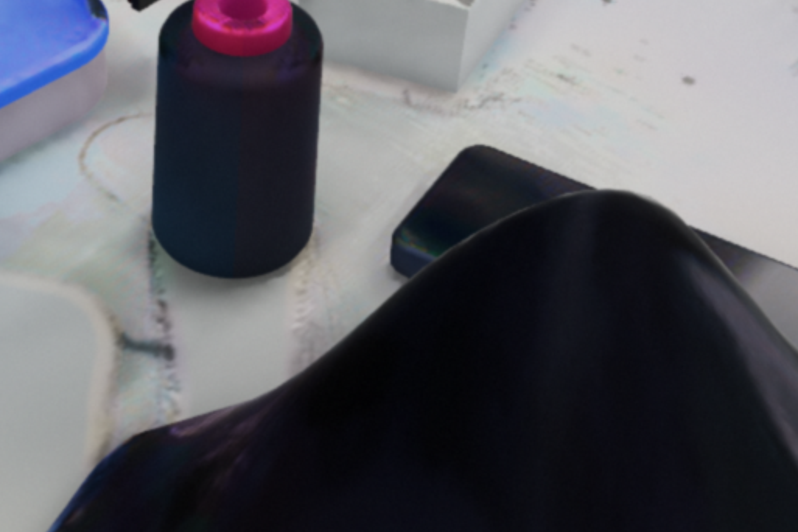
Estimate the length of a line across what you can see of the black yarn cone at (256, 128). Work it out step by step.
Actual size ~ 6.0 cm
Edge pixels: (155, 125), (318, 131)
Apparent size = sqrt((318 - 155)**2 + (131 - 125)**2) = 163 px
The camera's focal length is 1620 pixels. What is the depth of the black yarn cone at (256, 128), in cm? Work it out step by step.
Depth = focal length * actual size / apparent size = 1620 * 6.0 / 163 = 59.6 cm
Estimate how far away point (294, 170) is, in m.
0.601
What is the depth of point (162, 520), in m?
0.510
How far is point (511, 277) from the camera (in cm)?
49.8
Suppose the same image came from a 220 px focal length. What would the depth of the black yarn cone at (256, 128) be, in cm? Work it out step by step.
Depth = focal length * actual size / apparent size = 220 * 6.0 / 163 = 8.1 cm
